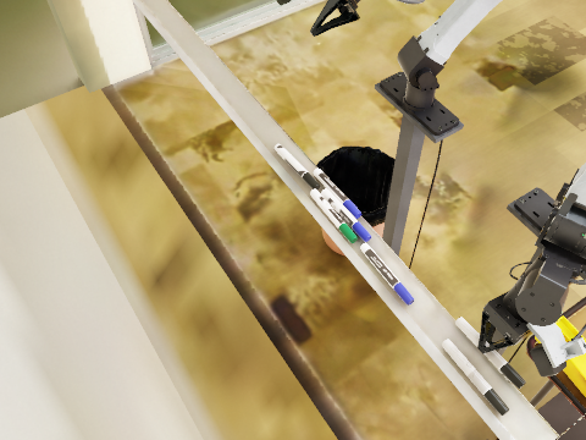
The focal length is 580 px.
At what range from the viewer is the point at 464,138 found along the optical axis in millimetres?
2315

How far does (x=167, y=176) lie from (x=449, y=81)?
1286 mm

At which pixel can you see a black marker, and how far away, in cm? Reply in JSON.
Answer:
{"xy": [463, 363], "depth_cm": 90.3}

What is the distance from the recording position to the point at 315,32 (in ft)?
3.078

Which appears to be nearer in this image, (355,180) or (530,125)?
(355,180)

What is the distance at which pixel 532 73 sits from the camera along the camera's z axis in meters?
2.538

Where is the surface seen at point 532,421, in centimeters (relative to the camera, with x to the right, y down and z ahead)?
(36.4, 30.5, 86.3)

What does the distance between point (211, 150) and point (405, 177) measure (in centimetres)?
108.2

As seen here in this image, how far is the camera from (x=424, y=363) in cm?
175.9

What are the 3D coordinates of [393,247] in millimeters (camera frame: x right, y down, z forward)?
(297, 81, 1692)

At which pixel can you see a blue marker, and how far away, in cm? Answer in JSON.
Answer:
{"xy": [368, 251], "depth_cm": 103.5}

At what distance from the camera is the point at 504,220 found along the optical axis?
206.8 centimetres

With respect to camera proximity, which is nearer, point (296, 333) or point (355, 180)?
point (296, 333)

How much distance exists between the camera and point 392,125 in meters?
2.371

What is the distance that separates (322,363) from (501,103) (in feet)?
4.583

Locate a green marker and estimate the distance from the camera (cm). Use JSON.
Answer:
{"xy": [332, 215], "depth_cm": 108.4}

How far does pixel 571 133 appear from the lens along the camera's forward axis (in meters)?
2.314

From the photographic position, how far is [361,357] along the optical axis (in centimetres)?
177.8

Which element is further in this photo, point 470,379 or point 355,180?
point 355,180

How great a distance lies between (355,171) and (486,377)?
1161 millimetres
